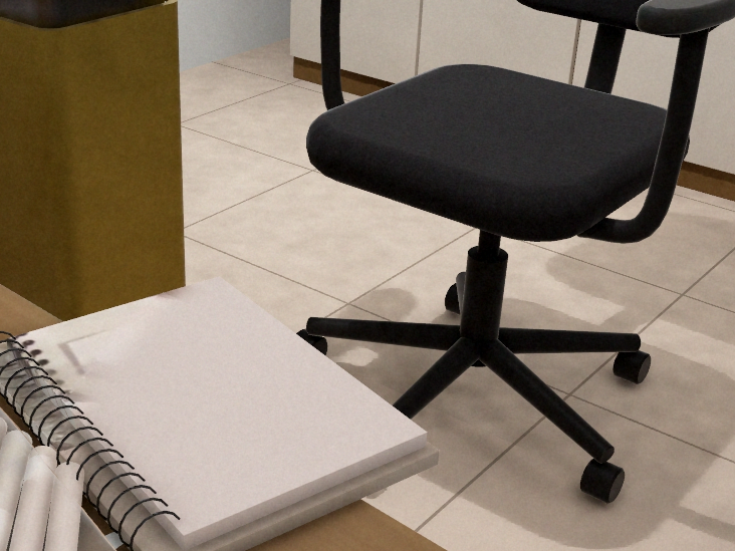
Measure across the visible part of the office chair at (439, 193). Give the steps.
True span ≈ 43.7 cm
Opposite edges: (310, 161), (636, 242)
Span in the image = √((636 - 310)² + (242 - 161)²) = 336 px
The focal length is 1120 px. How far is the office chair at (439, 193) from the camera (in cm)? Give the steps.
Depth = focal length · true span / span in the image = 1120 · 43.7 / 336 = 145.7 cm
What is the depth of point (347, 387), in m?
0.467
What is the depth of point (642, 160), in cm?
145.9
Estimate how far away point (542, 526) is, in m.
1.526
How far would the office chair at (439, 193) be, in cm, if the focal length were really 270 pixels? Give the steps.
Depth = focal length · true span / span in the image = 270 · 43.7 / 336 = 35.1 cm
